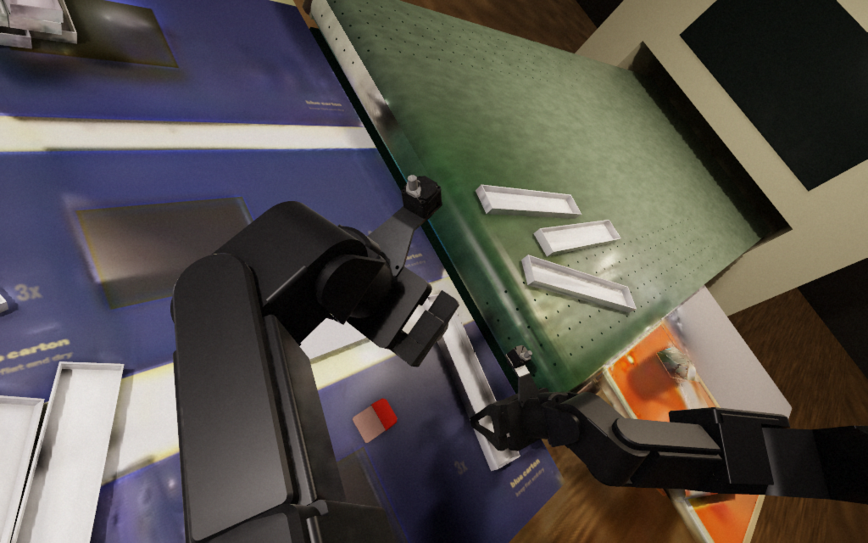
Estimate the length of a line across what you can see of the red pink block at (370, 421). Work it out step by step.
Actual span ≈ 5.6 cm
Opposite edges: (358, 430), (391, 409)
Span in the image = √((391 − 358)² + (430 − 409)²) = 39 px
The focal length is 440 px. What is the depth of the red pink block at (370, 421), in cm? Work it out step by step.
Depth = focal length × actual span ÷ span in the image = 440 × 5.6 ÷ 39 = 63.2 cm
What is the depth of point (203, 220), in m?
0.633
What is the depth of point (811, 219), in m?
1.646
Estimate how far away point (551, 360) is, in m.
0.741
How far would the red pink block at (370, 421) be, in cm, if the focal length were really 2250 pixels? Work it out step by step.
Depth = focal length × actual span ÷ span in the image = 2250 × 5.6 ÷ 39 = 323.1 cm
